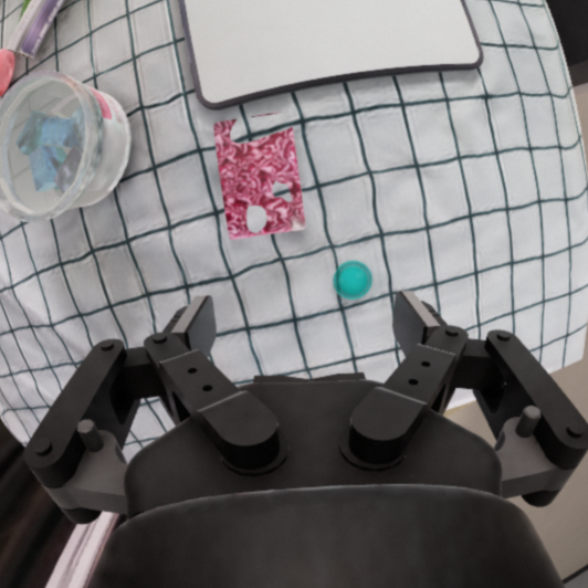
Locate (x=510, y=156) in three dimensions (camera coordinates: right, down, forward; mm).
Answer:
(176, -110, 218)

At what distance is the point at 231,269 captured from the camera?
0.247 meters

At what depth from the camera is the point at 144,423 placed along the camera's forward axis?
29.5 centimetres

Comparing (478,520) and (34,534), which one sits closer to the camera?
(478,520)

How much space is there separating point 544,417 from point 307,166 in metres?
0.210

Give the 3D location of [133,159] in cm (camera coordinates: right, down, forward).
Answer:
(-12.4, -10.0, 22.2)

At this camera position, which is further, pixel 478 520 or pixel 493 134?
pixel 493 134

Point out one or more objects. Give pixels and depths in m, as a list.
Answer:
- clear round plastic tub (107,164): 0.194 m
- pink patterned rectangle (276,163): 0.223 m

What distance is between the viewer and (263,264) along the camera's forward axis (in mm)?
246

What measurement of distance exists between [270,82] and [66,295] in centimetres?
24.7

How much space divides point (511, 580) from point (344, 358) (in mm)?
252

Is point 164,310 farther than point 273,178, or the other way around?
point 164,310

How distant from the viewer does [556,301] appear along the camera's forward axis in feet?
0.839

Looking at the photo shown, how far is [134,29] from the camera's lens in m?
0.187

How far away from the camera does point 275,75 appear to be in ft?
0.652

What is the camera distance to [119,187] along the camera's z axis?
0.229m

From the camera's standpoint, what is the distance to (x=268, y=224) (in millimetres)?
237

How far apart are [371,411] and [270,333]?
20.3cm
